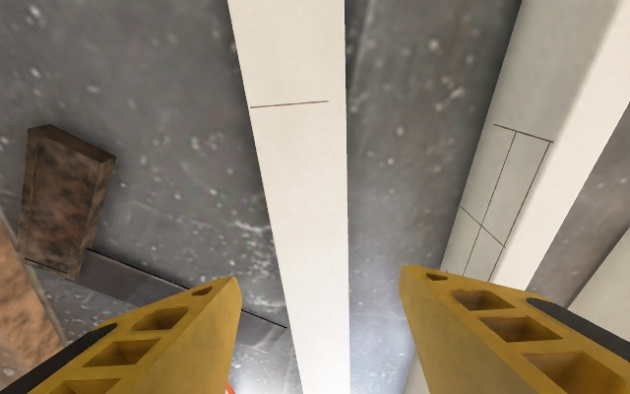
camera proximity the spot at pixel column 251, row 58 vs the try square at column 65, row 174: spot at pixel column 251, row 58
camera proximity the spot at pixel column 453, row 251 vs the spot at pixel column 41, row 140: spot at pixel column 41, row 140
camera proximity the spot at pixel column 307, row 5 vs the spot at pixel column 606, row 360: spot at pixel column 606, row 360
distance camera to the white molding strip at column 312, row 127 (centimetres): 10
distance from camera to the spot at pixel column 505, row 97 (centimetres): 11
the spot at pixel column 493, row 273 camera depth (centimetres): 12
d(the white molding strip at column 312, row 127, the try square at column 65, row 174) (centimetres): 13
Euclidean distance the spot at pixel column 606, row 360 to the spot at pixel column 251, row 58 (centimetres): 12
